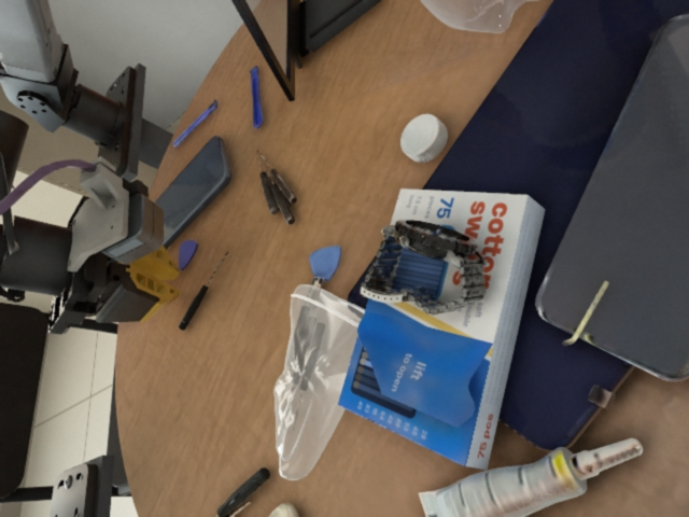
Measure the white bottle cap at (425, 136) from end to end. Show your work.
True size ~ 3.0 cm
Opposite edges: (407, 155), (440, 121)
Size in the image = sqrt((440 - 407)**2 + (155 - 121)**2) = 47 px
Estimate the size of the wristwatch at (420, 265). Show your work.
True size ~ 5.9 cm
Opposite edges: (375, 254), (484, 282)
Size in the image = sqrt((484 - 375)**2 + (282 - 254)**2) = 113 px
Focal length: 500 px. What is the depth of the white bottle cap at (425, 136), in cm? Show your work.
Distance = focal length * true size / size in the image = 500 * 3.0 / 47 = 31.9 cm
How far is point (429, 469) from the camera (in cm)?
26.8
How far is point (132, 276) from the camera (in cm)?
42.3
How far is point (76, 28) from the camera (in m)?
1.863
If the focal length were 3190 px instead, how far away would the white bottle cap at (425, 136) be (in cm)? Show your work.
Distance = focal length * true size / size in the image = 3190 * 3.0 / 47 = 203.6 cm
